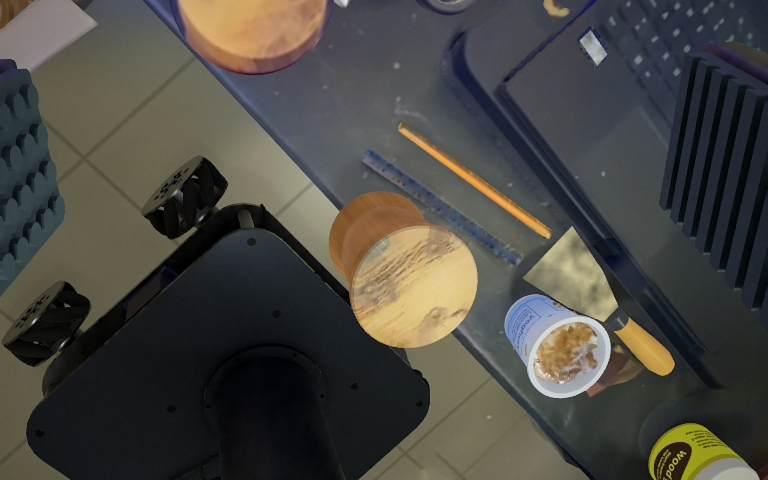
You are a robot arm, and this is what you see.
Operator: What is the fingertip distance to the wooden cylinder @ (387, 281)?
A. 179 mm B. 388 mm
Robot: B
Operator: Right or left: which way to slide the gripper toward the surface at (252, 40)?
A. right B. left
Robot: B
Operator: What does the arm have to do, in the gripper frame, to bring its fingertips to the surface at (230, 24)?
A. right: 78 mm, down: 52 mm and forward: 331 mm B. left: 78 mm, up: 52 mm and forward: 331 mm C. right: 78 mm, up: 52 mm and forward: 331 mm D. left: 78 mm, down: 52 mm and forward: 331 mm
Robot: D
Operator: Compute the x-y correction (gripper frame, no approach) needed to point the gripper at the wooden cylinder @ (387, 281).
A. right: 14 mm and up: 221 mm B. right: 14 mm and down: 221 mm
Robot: B
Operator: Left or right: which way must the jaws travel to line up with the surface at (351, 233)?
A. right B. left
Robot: B
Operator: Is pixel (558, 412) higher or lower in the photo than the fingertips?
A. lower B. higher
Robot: A
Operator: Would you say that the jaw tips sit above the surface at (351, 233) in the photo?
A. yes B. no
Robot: A
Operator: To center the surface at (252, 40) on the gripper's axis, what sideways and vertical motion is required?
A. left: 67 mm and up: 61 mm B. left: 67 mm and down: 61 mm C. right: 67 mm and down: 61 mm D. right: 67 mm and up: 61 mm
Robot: B
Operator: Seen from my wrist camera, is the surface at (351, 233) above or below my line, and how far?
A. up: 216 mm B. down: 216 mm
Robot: B
